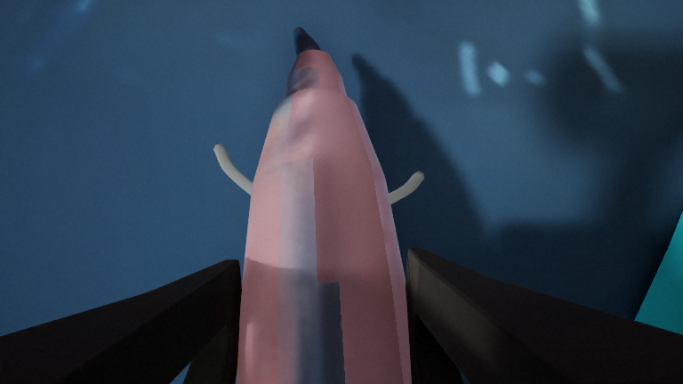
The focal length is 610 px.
How far is point 623,101 from me, looking through this camera?
(a) 458 mm (b) 187 mm (c) 292 mm
(b)
how much further is point 141,179 than point 378,178 from the cam
(a) 70 mm (b) 150 mm
(a)
Is point 381,362 nearer to the point the photo was taken from than point 577,87?
(a) Yes (b) No
(a)
